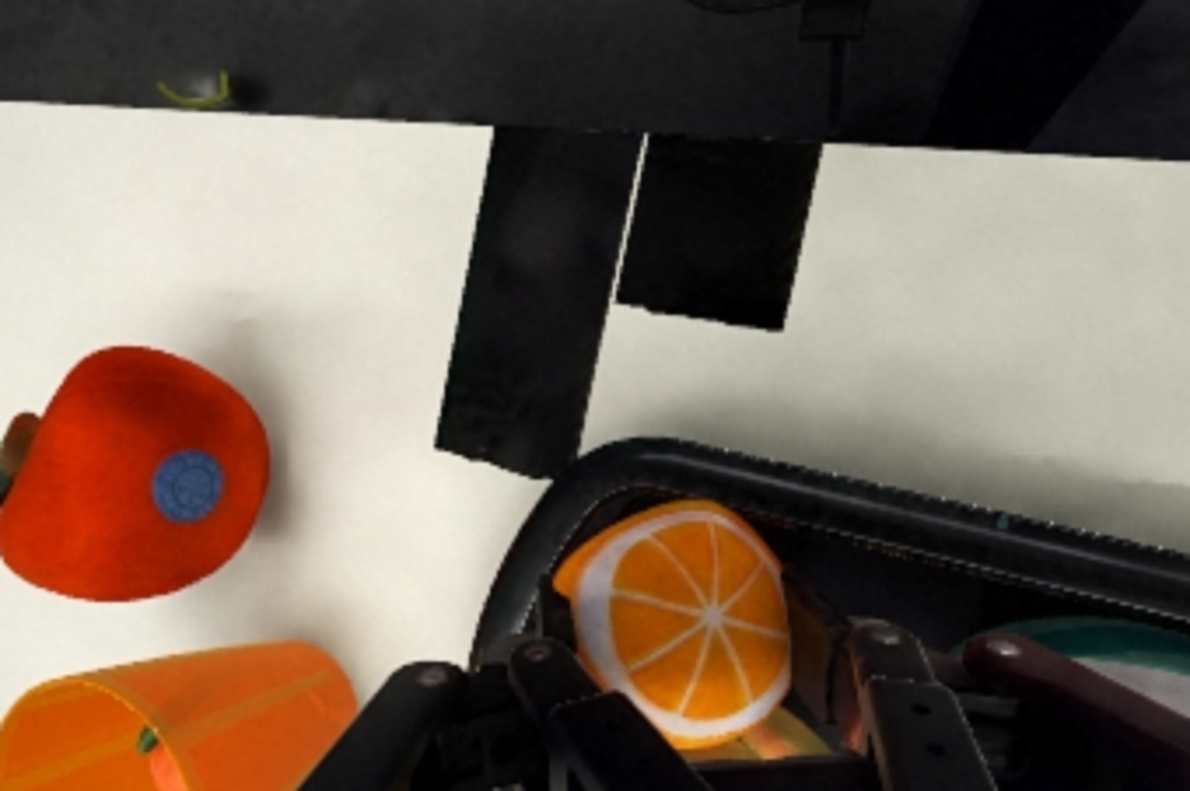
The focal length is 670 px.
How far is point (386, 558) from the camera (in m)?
0.234
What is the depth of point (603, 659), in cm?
14.4
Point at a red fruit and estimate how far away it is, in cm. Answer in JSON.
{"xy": [106, 449], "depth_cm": 18.3}
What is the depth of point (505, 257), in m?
0.214
